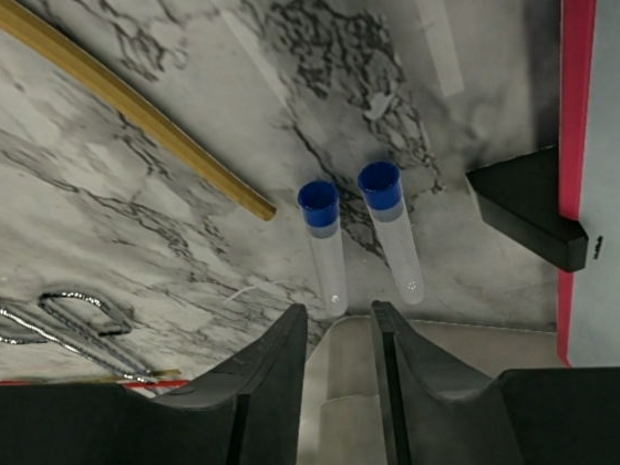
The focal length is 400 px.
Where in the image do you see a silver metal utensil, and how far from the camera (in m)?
(27, 320), 0.215 m

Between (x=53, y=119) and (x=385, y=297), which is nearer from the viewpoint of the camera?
(x=53, y=119)

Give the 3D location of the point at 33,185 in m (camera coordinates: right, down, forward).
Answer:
(-0.088, -0.015, 0.139)

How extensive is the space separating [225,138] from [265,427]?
0.078 m

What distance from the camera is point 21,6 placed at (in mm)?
91

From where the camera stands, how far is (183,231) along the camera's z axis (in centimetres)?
15.8

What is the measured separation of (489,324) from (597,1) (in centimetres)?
20.2

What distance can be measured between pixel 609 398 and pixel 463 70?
0.088 m

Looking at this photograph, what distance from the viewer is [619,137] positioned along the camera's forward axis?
7.2 cm

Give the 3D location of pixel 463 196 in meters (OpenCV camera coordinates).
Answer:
(0.054, -0.013, 0.137)

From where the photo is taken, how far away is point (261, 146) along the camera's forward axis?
0.400 feet

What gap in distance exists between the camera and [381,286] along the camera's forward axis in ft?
0.624

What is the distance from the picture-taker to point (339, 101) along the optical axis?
4.24 inches

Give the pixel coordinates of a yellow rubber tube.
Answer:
(1, 6)

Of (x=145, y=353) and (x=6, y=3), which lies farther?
(x=145, y=353)

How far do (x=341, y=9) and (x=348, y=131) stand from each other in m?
0.034

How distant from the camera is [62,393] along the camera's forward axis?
0.124 ft

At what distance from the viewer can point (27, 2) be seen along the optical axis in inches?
3.62

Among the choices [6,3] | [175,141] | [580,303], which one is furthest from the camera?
[580,303]
